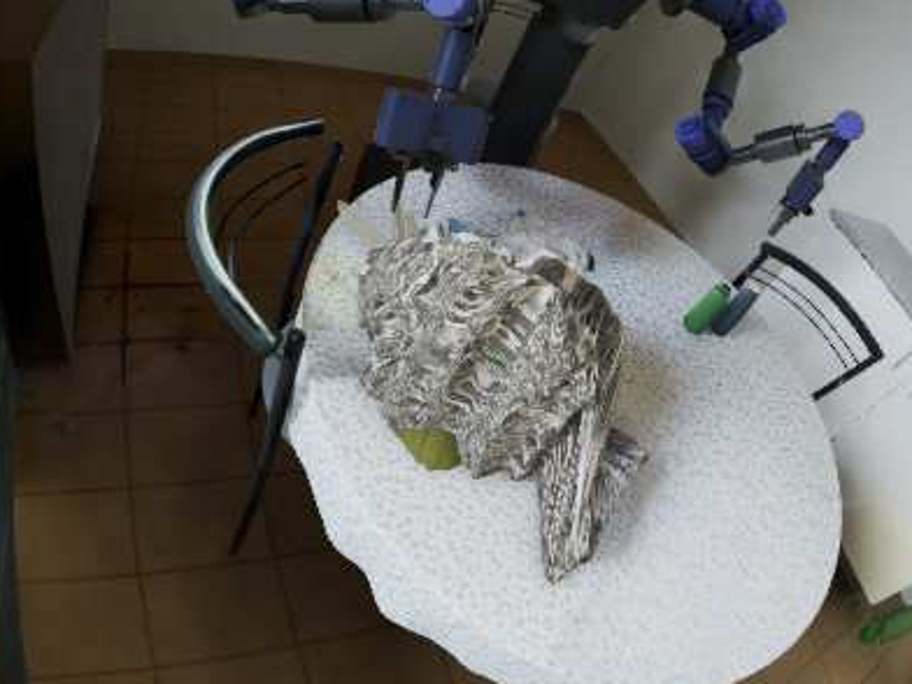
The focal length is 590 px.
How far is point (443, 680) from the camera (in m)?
1.163
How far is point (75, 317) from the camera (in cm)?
139.6
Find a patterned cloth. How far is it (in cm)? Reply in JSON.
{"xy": [473, 329], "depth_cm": 56.3}
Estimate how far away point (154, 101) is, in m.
2.136
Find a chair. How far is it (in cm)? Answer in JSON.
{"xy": [259, 143], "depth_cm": 79.8}
